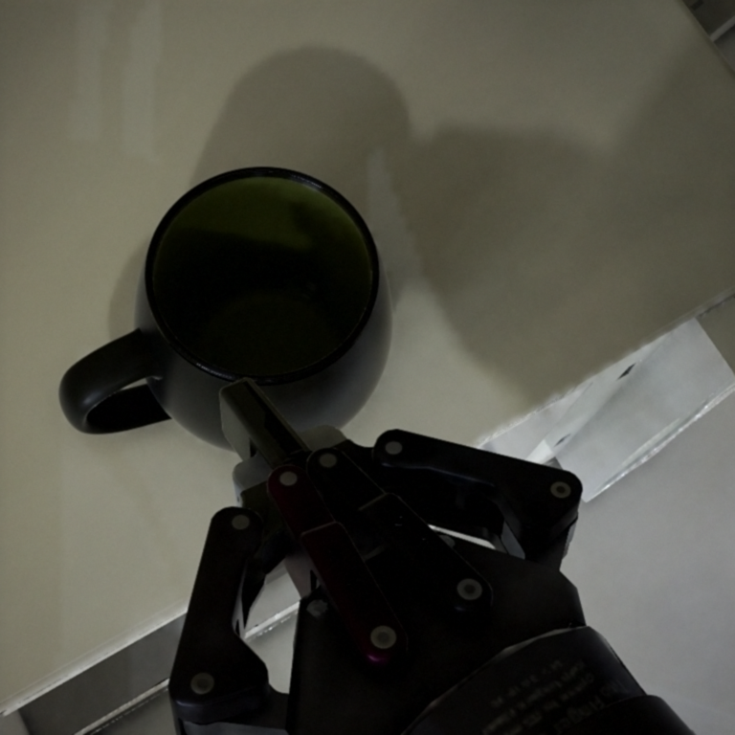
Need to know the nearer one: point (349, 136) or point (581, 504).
point (349, 136)
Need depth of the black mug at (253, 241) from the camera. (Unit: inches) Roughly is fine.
21
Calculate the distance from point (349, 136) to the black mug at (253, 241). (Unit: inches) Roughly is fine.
4
